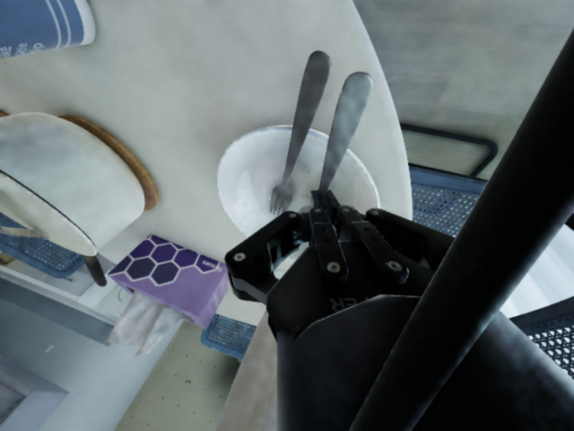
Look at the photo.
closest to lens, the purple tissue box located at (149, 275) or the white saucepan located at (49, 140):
white saucepan
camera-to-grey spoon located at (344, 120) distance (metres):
0.098
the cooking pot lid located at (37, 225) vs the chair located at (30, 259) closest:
cooking pot lid
